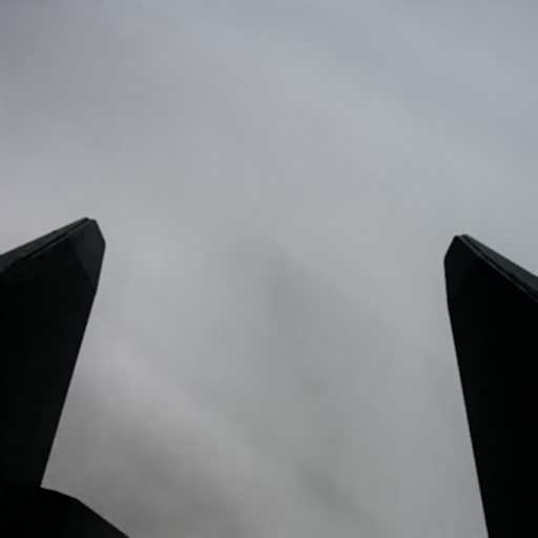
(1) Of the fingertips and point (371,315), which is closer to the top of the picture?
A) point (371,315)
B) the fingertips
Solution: B
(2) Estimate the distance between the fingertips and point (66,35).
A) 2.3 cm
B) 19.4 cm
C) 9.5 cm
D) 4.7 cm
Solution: B
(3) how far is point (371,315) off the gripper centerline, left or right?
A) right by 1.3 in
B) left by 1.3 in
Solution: A
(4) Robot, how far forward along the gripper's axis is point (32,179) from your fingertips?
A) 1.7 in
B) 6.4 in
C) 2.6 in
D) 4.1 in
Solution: C
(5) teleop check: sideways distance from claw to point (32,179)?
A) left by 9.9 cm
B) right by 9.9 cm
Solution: A
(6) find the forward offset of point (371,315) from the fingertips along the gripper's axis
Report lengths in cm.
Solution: 1.2 cm
